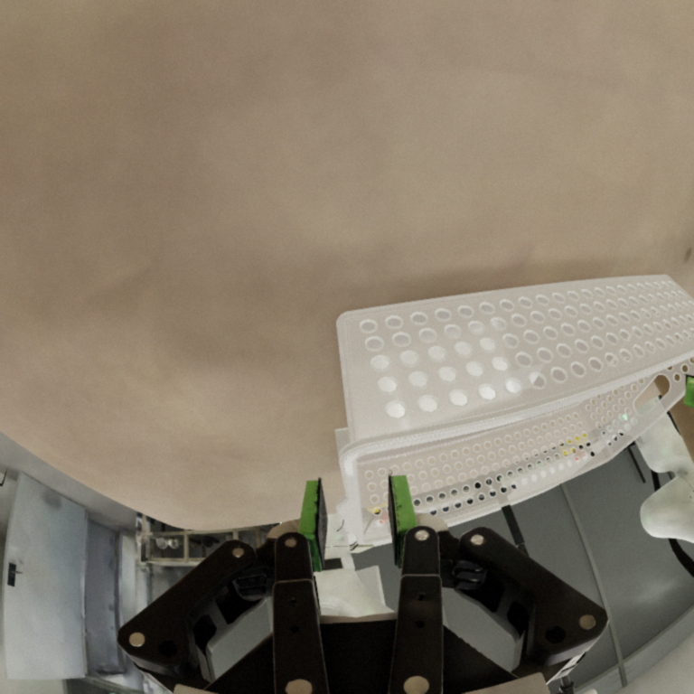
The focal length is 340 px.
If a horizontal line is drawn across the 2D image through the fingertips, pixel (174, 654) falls below it.
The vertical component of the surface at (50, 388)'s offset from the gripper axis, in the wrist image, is 4 cm up.
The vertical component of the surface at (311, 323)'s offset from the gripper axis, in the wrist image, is 8 cm up.
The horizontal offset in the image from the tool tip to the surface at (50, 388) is 20 cm left.
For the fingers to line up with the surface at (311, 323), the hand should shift 2 cm left.
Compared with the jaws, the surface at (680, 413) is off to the right.
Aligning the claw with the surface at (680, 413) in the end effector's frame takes 42 cm right and 4 cm down.
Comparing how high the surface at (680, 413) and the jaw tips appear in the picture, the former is higher.
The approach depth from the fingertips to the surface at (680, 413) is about 13 cm.
